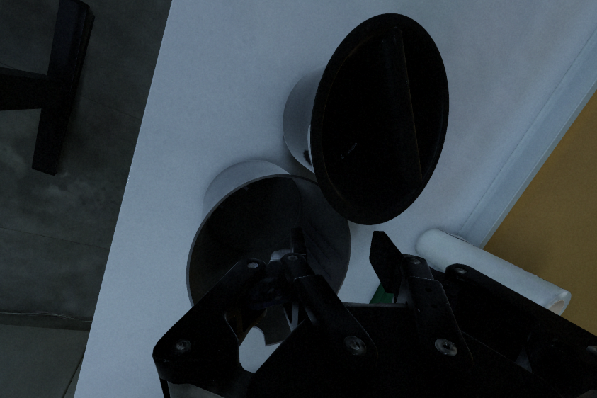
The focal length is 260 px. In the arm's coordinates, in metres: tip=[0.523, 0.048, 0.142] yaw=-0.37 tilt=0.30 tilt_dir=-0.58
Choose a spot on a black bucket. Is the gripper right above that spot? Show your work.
Black bucket: pixel (353, 98)
Going straight down, the gripper lands at: (265, 169)
Error right in the picture ≈ 0.127 m
Error up in the picture ≈ 0.092 m
Picture right, in the arm's axes = (cos(yaw), sin(yaw)) = (cos(-0.37), sin(-0.37)) = (0.932, -0.362)
Picture up, in the arm's axes = (-sin(yaw), cos(yaw)) = (0.362, 0.932)
Move = error right × picture right + error up × picture up = 0.127 × (0.932, -0.362) + 0.092 × (0.362, 0.932) = (0.152, 0.040) m
New position = tip + move = (0.523, 0.048) + (0.152, 0.040) = (0.675, 0.088) m
Distance to move = √(0.152² + 0.040²) = 0.157 m
Lined up (within 0.02 m)? 0.157 ≥ 0.02, so no
